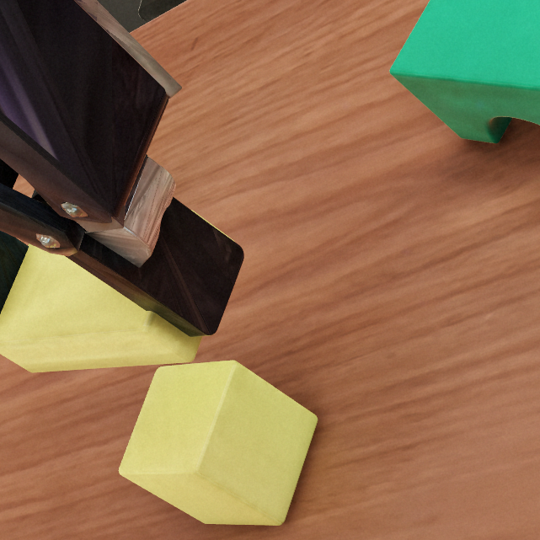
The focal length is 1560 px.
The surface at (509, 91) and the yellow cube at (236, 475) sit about 10.4 centimetres from each other.
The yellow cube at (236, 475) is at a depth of 35.3 centimetres.
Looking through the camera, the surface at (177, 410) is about 36.1 centimetres away.
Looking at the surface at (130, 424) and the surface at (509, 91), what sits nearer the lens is the surface at (509, 91).
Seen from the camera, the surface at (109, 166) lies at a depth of 26.9 centimetres.
